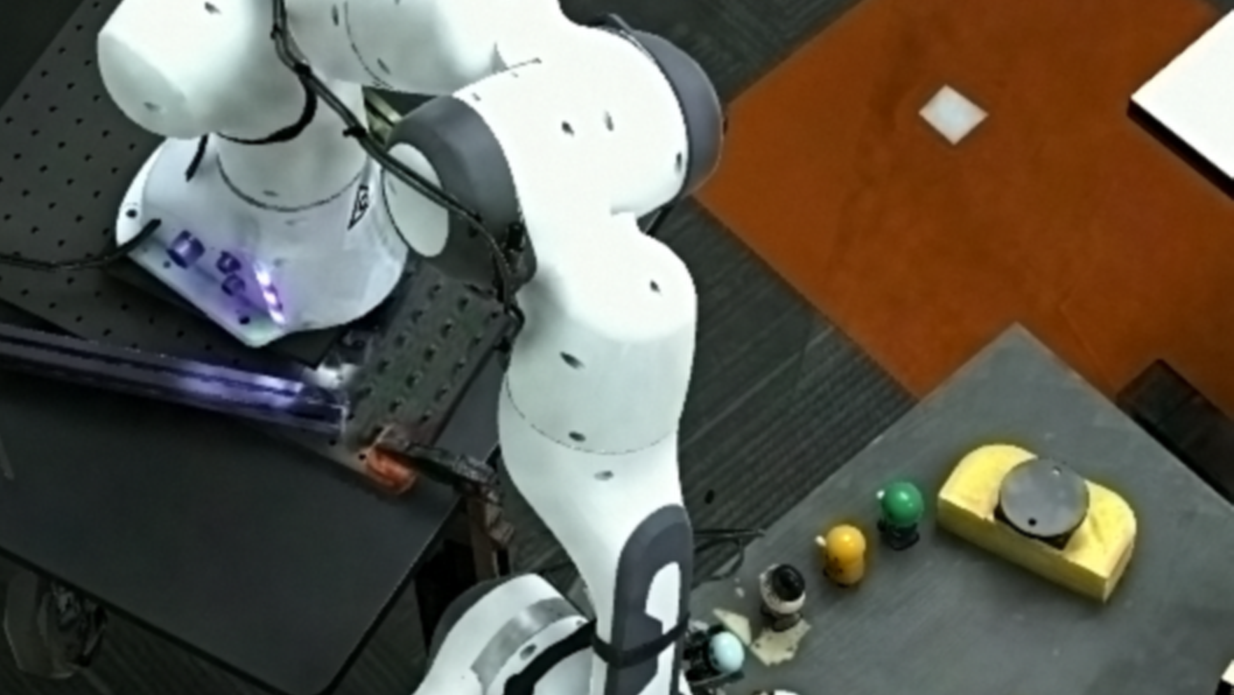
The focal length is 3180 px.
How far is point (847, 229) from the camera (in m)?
3.553
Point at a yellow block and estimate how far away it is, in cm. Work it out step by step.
Location: (1006, 488)
Edge pixels: (954, 470), (1128, 557)
Size in the image = √((1128 - 954)² + (557 - 470)²) = 195 px
True size ≈ 15.1 cm
Depth = focal length × true size / size in the image = 3180 × 15.1 / 195 = 246.2 cm
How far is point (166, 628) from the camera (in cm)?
232.7
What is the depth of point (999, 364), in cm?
259.8
